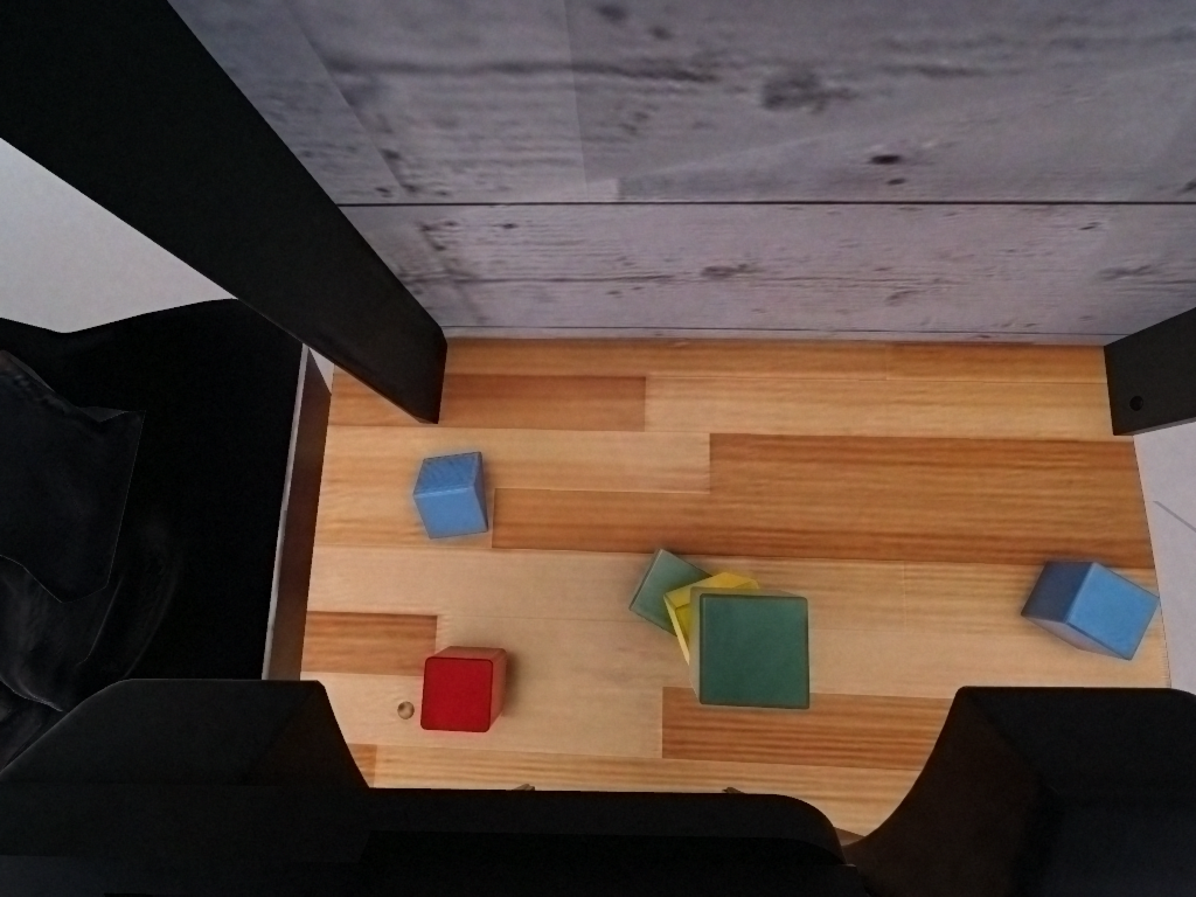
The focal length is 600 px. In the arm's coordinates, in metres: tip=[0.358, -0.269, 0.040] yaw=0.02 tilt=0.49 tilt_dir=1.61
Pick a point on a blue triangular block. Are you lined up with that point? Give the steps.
Blue triangular block: at (459, 507)
Where the gripper would land: (628, 679)
Error right in the picture ≈ -0.077 m
Error up in the picture ≈ 0.079 m
Picture right, in the arm's axes = (cos(yaw), sin(yaw)) = (cos(0.02), sin(0.02)) = (1.000, 0.020)
Picture up, in the arm's axes = (-sin(yaw), cos(yaw)) = (-0.020, 1.000)
Move = error right × picture right + error up × picture up = -0.077 × (1.000, 0.020) + 0.079 × (-0.020, 1.000) = (-0.079, 0.077) m
Goal = tip + move = (0.358, -0.269) + (-0.079, 0.077) = (0.279, -0.192) m
Length of the move = √((-0.079)² + 0.077²) = 0.110 m
Lined up (within 0.02 m)? 0.110 ≥ 0.02, so no
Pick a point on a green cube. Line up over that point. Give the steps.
Green cube: at (742, 624)
Where the gripper would land: (628, 679)
Error right in the picture ≈ 0.031 m
Error up in the picture ≈ 0.040 m
Picture right, in the arm's axes = (cos(yaw), sin(yaw)) = (cos(0.02), sin(0.02)) = (1.000, 0.020)
Picture up, in the arm's axes = (-sin(yaw), cos(yaw)) = (-0.020, 1.000)
Move = error right × picture right + error up × picture up = 0.031 × (1.000, 0.020) + 0.040 × (-0.020, 1.000) = (0.030, 0.041) m
Goal = tip + move = (0.358, -0.269) + (0.030, 0.041) = (0.388, -0.228) m
Length of the move = √(0.030² + 0.041²) = 0.051 m
Lined up to begin with (within 0.02 m)? 0.051 ≥ 0.02, so no
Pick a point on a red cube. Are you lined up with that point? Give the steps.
Red cube: at (459, 673)
Where the gripper would land: (628, 679)
Error right in the picture ≈ -0.071 m
Error up in the picture ≈ 0.008 m
Picture right, in the arm's axes = (cos(yaw), sin(yaw)) = (cos(0.02), sin(0.02)) = (1.000, 0.020)
Picture up, in the arm's axes = (-sin(yaw), cos(yaw)) = (-0.020, 1.000)
Move = error right × picture right + error up × picture up = -0.071 × (1.000, 0.020) + 0.008 × (-0.020, 1.000) = (-0.071, 0.007) m
Goal = tip + move = (0.358, -0.269) + (-0.071, 0.007) = (0.287, -0.262) m
Length of the move = √((-0.071)² + 0.007²) = 0.071 m
Lined up (within 0.02 m)? 0.071 ≥ 0.02, so no
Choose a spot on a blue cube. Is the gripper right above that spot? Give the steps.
Blue cube: at (1086, 620)
Where the gripper would land: (628, 679)
Error right in the picture ≈ 0.186 m
Error up in the picture ≈ 0.030 m
Picture right, in the arm's axes = (cos(yaw), sin(yaw)) = (cos(0.02), sin(0.02)) = (1.000, 0.020)
Picture up, in the arm's axes = (-sin(yaw), cos(yaw)) = (-0.020, 1.000)
Move = error right × picture right + error up × picture up = 0.186 × (1.000, 0.020) + 0.030 × (-0.020, 1.000) = (0.185, 0.034) m
Goal = tip + move = (0.358, -0.269) + (0.185, 0.034) = (0.543, -0.235) m
Length of the move = √(0.185² + 0.034²) = 0.188 m
Lined up (within 0.02 m)? 0.188 ≥ 0.02, so no
